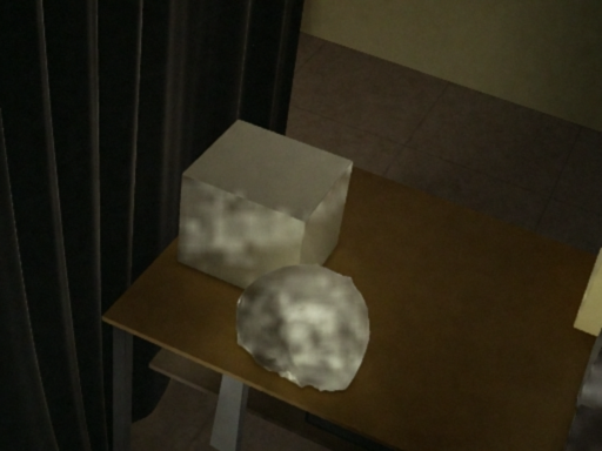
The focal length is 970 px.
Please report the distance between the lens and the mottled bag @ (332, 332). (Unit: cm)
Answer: 173 centimeters or so.
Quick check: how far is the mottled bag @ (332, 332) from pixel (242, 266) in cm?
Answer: Somewhere around 32 centimeters.
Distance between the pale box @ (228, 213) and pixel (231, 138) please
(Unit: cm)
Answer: Approximately 19 centimeters.
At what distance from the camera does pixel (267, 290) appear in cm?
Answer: Its depth is about 177 centimeters.
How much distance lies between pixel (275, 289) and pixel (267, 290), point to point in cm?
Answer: Around 2 centimeters.
